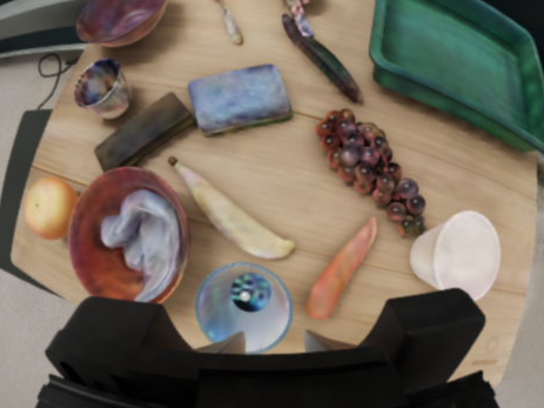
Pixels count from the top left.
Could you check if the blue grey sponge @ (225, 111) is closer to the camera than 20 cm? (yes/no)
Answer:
no
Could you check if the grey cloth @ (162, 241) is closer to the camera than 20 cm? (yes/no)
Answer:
no
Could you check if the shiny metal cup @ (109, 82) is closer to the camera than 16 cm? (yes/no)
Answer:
no
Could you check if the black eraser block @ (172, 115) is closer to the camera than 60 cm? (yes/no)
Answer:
yes
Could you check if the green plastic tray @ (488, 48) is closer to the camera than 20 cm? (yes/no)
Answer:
no
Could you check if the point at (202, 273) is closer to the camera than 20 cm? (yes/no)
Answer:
no
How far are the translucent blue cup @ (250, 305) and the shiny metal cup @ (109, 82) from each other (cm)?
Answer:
about 35.0 cm
